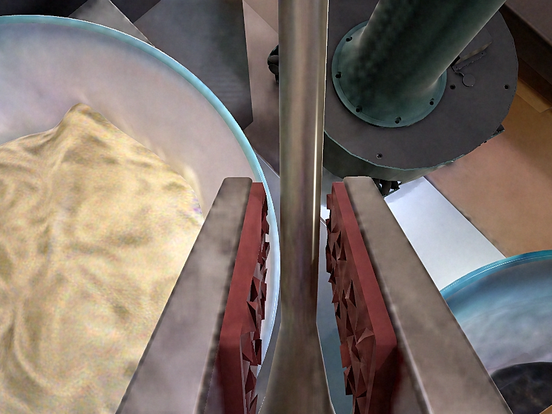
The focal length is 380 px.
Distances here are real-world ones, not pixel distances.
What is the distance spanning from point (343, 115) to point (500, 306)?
2.170ft

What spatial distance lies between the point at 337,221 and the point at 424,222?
1074 mm

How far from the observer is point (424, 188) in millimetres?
1068

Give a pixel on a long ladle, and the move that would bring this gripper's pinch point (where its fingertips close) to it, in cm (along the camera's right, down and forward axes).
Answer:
(299, 391), offset (0.0, 2.8, -1.2)

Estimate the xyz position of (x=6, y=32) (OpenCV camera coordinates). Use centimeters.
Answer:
(-13.3, -8.7, 18.8)

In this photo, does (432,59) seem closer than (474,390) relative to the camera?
No

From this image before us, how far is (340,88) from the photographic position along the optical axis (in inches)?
32.07

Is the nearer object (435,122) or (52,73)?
(52,73)

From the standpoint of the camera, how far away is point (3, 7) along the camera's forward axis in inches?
9.73

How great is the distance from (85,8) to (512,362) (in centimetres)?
36.9

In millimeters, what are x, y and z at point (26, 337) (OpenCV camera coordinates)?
(-118, 62, 180)

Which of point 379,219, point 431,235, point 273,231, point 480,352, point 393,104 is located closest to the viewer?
point 379,219

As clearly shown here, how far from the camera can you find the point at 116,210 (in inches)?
7.73

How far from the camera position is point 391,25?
0.592 m

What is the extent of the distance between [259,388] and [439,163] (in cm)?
70.2

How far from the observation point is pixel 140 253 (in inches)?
7.67

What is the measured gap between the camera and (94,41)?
18.9 centimetres

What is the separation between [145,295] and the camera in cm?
18.9
